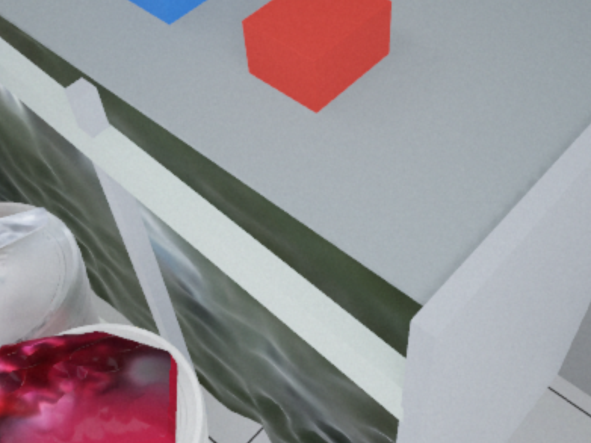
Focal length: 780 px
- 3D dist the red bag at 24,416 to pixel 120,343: 15.7 cm
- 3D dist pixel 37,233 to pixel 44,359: 28.4 cm
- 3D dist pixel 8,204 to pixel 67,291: 21.4 cm
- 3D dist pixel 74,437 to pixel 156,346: 18.5 cm
